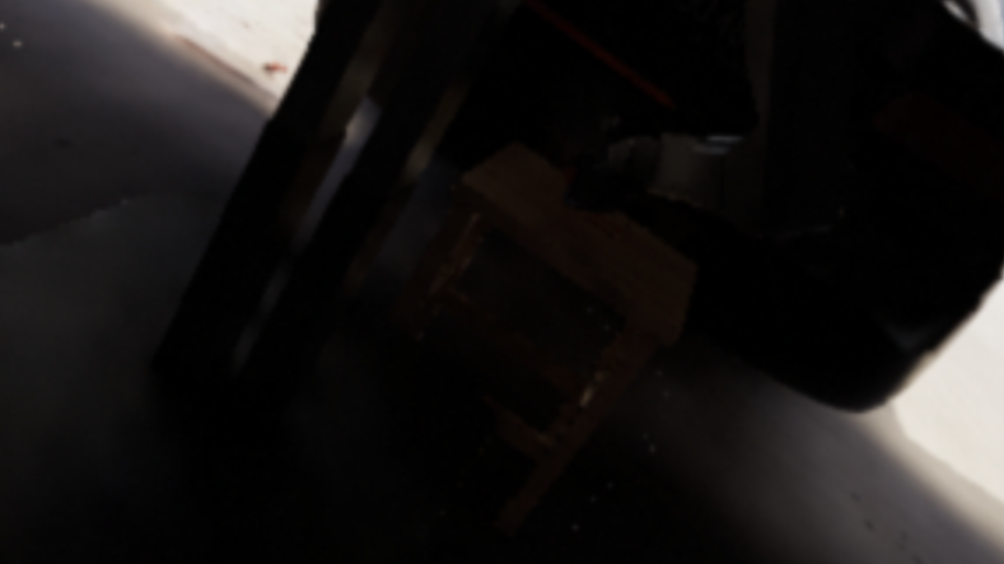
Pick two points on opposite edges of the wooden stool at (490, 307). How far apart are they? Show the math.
True size ≈ 37.8 cm
Edges: (425, 252), (612, 409)
Apparent size = √((612 - 425)² + (409 - 252)²) = 244 px
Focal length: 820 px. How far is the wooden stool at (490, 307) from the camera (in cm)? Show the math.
Distance from the camera = focal length × true size / apparent size = 820 × 37.8 / 244 = 127.0 cm
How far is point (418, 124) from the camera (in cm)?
78.8
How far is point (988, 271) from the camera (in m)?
1.657
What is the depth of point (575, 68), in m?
1.508
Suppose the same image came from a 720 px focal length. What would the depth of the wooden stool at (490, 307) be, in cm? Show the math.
Distance from the camera = focal length × true size / apparent size = 720 × 37.8 / 244 = 111.5 cm
